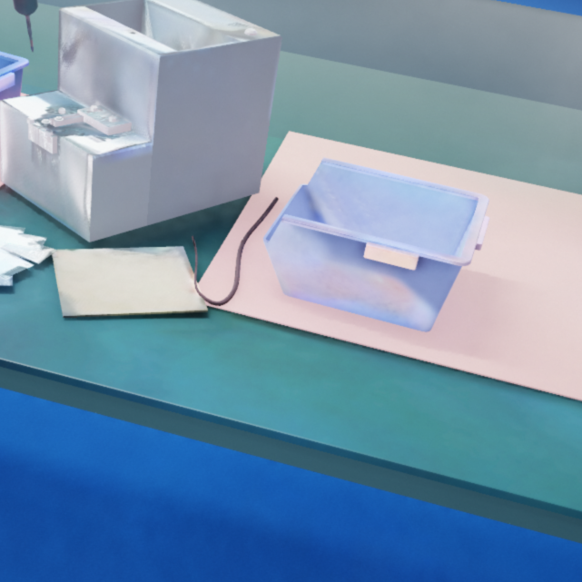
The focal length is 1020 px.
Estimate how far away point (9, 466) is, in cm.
180.2
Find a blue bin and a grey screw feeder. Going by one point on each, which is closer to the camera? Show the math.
Blue bin: at (376, 246), depth ≈ 70.5 cm
Grey screw feeder: at (142, 132), depth ≈ 78.4 cm
Comparison: 70.5 < 78.4
Closer to the camera: blue bin
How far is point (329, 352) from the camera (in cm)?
71.1
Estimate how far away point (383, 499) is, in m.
1.84
